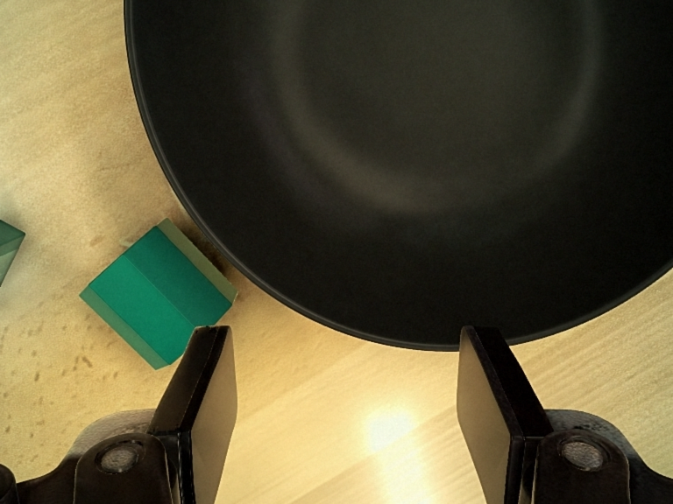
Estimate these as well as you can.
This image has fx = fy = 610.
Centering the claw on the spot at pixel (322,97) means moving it 6 mm left and 44 mm up.
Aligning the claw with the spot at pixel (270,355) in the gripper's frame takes 28 mm left and 56 mm down.
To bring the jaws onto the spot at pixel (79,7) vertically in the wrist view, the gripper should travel 74 mm up.
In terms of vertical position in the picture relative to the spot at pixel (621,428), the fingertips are further up.
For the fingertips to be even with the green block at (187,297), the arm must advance 68 mm.
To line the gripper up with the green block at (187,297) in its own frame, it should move 51 mm left and 16 mm down.
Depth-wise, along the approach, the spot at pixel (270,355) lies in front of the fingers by 98 mm.
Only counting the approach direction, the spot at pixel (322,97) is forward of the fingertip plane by 106 mm.
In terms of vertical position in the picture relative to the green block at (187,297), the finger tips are further down.
